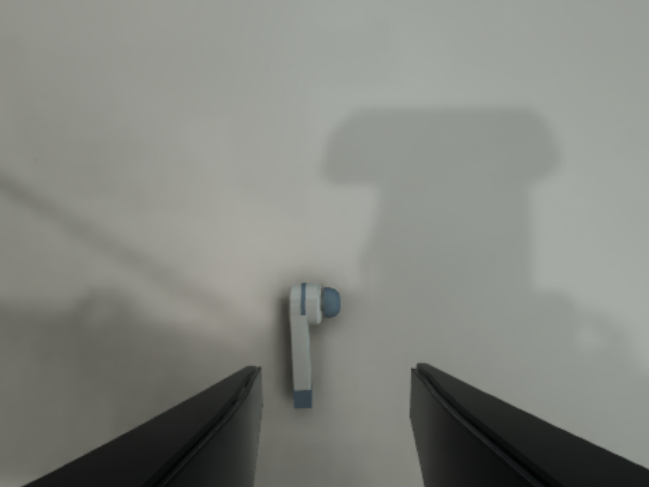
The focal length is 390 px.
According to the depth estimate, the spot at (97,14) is 150 mm from the camera.
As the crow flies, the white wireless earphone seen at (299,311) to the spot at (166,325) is 50 mm.
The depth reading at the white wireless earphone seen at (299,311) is 127 mm.
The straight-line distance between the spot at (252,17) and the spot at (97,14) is 59 mm.
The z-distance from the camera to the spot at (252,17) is 150 mm.
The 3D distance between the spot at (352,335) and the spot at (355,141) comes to 71 mm.
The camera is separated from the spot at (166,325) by 139 mm.
